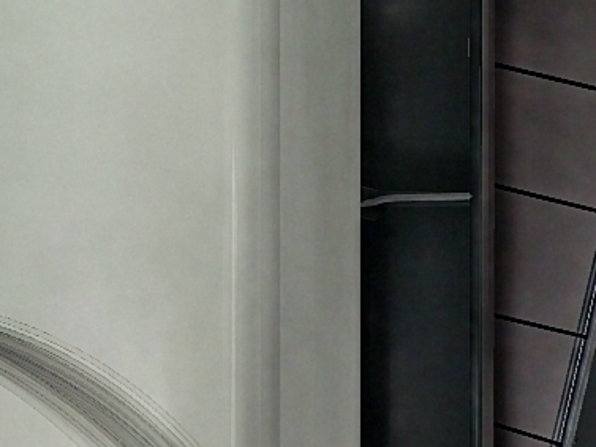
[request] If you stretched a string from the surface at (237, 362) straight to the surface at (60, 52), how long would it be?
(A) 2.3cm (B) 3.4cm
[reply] B
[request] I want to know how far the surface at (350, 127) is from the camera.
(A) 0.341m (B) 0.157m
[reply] B
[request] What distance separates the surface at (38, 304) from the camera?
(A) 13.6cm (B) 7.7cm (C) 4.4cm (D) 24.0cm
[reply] A
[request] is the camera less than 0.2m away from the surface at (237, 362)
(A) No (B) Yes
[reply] B
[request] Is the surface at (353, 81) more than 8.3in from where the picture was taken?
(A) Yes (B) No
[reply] B
